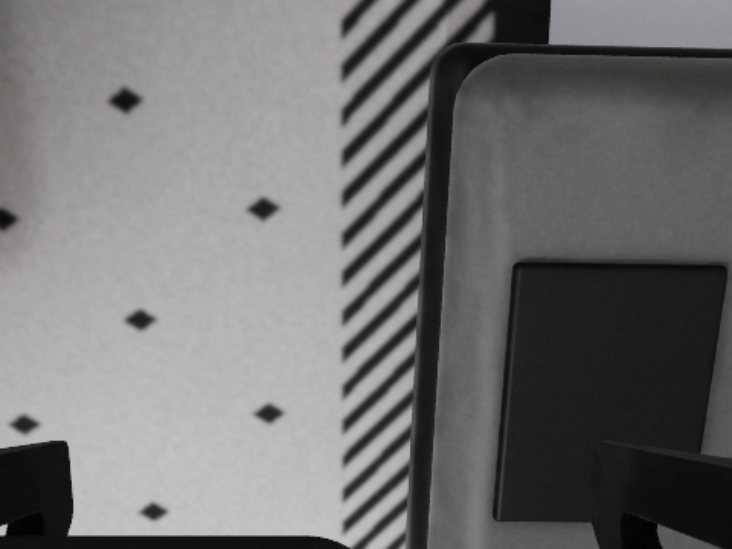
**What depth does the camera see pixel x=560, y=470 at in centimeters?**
roughly 62.7 cm

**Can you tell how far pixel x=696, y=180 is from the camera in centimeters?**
roughly 58.4 cm

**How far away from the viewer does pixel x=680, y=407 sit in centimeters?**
roughly 62.0 cm

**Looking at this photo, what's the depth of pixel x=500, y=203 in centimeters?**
roughly 58.1 cm

